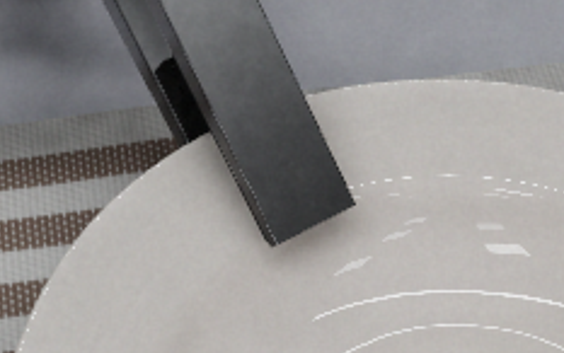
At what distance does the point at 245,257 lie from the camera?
42.5 centimetres

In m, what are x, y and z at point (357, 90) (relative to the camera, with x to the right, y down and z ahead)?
(0.019, -0.021, 0.451)

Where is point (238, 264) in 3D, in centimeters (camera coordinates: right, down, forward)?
(-1.0, 2.1, 42.4)

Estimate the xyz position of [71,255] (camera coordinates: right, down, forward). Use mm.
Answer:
(-48, 18, 410)

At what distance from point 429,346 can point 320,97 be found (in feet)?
0.221

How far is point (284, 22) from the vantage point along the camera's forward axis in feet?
1.766

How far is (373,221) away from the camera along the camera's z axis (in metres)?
0.441

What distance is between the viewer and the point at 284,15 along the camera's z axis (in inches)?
21.29

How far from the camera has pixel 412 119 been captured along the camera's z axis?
448 millimetres

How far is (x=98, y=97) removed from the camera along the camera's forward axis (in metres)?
0.514

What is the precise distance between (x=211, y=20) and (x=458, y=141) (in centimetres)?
7.0

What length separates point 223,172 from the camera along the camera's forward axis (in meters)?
0.432

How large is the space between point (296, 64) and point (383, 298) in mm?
107

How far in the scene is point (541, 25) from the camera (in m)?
0.539

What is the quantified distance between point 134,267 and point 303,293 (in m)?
0.046

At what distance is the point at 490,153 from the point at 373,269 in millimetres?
41

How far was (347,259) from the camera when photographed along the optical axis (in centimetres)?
44.0
